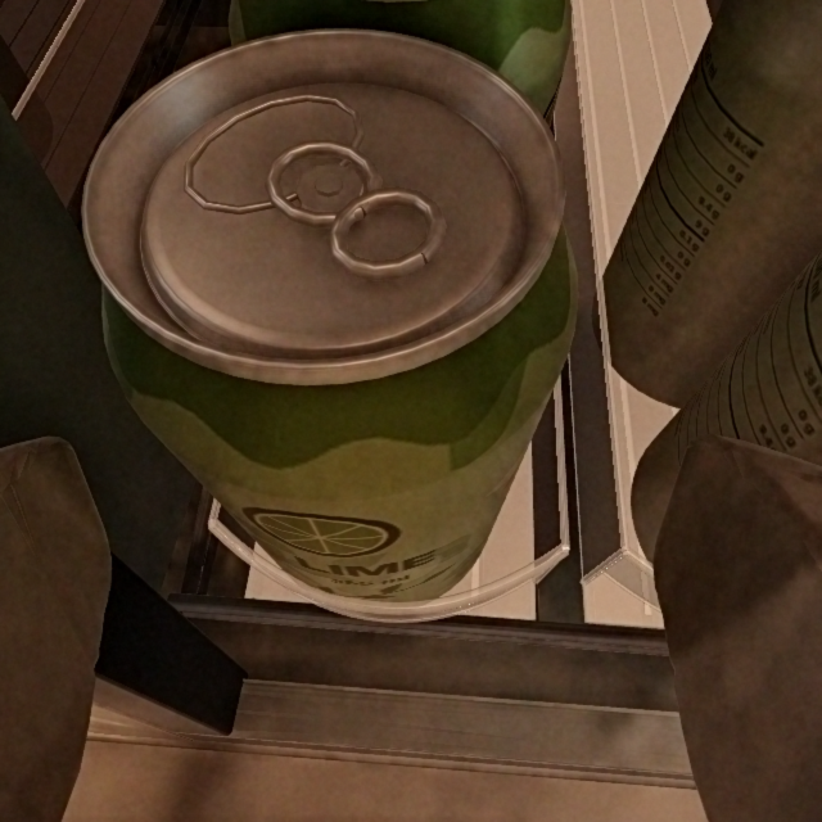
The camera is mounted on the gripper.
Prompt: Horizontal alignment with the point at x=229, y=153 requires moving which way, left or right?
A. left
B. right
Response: A

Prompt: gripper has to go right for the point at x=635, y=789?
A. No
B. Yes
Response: B

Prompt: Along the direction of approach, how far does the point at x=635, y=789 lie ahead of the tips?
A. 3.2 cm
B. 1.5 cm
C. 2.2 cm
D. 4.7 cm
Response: D

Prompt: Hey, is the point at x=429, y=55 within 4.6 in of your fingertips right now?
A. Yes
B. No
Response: A

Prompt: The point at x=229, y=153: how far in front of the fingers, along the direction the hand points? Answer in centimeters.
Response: 0.8 cm

